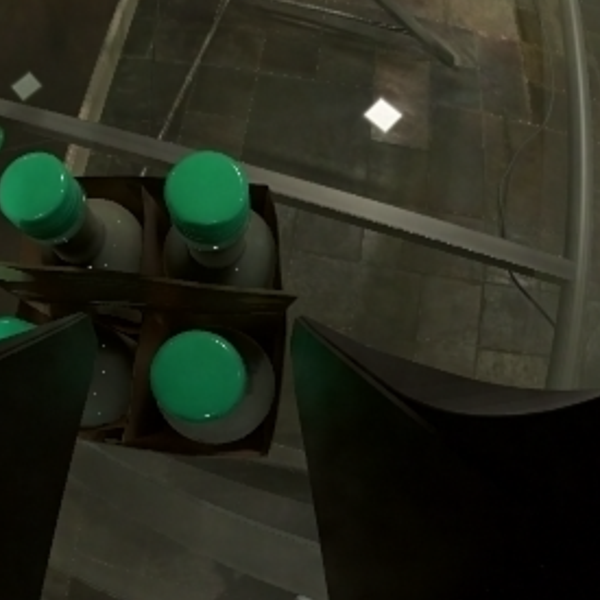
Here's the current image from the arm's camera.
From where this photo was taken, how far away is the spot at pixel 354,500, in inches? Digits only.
2.7
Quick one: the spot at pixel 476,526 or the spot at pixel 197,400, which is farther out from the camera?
spot at pixel 197,400
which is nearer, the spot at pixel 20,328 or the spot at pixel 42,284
spot at pixel 20,328
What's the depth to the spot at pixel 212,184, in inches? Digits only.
5.5
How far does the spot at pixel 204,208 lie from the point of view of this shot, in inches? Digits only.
5.4
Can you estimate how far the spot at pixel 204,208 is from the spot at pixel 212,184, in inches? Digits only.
0.3
